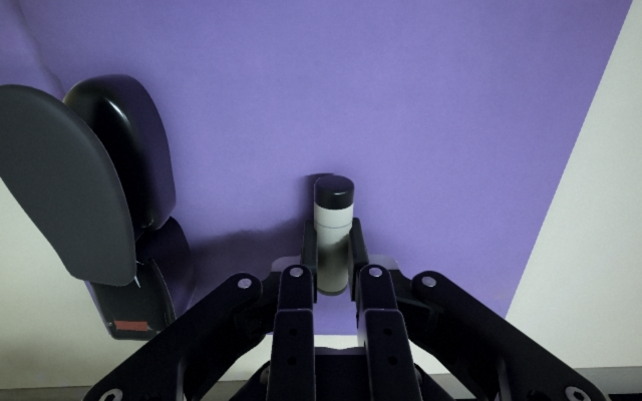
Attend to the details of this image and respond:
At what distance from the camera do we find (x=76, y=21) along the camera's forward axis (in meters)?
0.12

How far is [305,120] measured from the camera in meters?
0.14

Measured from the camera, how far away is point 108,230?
11.5cm

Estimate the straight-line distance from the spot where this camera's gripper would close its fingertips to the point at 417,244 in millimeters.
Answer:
50

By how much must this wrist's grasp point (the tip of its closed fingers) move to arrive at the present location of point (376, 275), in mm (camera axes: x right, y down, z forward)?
(15, 10, -47)

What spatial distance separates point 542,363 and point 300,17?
139 mm

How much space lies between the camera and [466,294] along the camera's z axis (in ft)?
0.36

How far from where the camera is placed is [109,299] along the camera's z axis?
14.5 centimetres

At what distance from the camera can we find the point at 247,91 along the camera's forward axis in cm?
13.8

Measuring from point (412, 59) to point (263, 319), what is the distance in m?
0.12

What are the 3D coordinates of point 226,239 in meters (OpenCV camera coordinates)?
(-0.052, 0.021, 0.175)

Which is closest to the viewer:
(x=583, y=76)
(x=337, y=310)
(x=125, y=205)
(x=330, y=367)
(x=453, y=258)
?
(x=330, y=367)

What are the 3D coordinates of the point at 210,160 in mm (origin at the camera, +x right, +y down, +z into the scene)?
(-53, -19, 153)

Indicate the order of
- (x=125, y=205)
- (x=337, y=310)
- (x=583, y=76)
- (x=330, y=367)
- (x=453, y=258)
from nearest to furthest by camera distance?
(x=330, y=367) < (x=125, y=205) < (x=583, y=76) < (x=453, y=258) < (x=337, y=310)

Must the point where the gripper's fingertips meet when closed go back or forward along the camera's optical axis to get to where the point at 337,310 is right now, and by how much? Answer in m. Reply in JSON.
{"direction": "forward", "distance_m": 0.037}

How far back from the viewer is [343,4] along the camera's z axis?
0.12 m

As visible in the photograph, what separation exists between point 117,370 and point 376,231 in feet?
0.41

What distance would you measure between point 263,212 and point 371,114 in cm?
7.3

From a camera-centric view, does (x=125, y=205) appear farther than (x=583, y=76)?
No

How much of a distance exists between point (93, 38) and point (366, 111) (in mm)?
115

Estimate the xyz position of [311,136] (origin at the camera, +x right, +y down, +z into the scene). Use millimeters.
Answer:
(-4, -29, 147)

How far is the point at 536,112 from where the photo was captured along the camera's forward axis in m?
0.14

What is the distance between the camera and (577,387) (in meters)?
0.08

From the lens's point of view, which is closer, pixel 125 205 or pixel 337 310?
pixel 125 205

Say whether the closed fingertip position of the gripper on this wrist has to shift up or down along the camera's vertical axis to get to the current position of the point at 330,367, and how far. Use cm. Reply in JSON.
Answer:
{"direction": "down", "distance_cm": 2.9}

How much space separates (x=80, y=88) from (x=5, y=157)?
3.4cm

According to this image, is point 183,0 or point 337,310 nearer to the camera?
point 183,0
